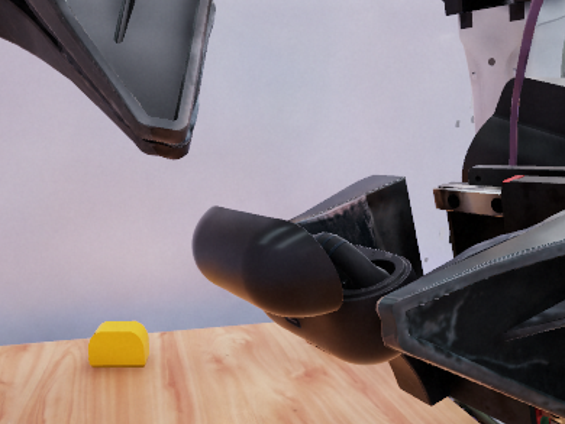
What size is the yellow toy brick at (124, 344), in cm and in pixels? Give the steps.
Physical span ≈ 6.4 cm
Endpoints: (88, 344), (149, 344)
Span in pixels = 149 - 88 = 61 px
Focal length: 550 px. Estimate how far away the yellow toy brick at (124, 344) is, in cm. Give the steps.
Distance = focal length * physical span / span in pixels = 550 * 6.4 / 61 = 57.7 cm
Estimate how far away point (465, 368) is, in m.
0.126
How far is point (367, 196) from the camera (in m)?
0.205
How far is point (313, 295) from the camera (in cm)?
11.8
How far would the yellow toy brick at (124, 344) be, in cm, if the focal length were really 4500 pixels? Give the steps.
Distance = focal length * physical span / span in pixels = 4500 * 6.4 / 61 = 472.1 cm
